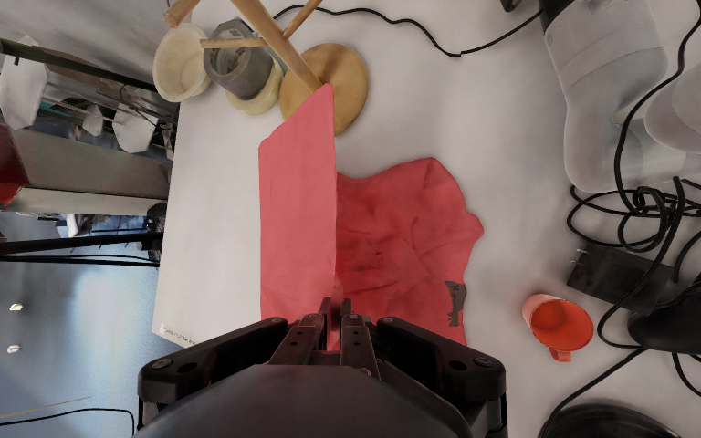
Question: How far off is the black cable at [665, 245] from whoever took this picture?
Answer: 20.7 cm

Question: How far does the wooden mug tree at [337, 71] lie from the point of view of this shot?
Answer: 37.7 cm

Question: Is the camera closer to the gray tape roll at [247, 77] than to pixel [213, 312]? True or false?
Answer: True

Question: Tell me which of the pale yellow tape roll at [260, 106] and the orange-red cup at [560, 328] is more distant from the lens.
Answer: The pale yellow tape roll

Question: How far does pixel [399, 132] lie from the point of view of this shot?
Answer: 35.7 cm

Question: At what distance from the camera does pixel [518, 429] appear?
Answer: 30.0 cm

